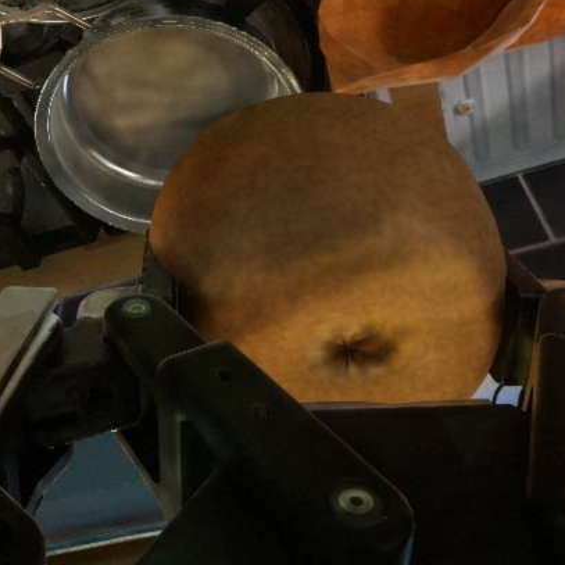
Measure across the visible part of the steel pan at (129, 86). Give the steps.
Actual size: about 8.3 cm
Edges: (39, 154), (210, 1)
Size in pixels = sqrt((210 - 39)^2 + (154 - 1)^2) = 229 px
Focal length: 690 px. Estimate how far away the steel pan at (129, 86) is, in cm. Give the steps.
Distance from the camera = focal length * actual size / size in pixels = 690 * 8.3 / 229 = 25.0 cm
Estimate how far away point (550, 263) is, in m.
0.31
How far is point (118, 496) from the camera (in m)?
0.27
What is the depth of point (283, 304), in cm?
12.6
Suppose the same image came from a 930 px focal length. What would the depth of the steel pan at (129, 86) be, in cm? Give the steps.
Distance from the camera = focal length * actual size / size in pixels = 930 * 8.3 / 229 = 33.7 cm
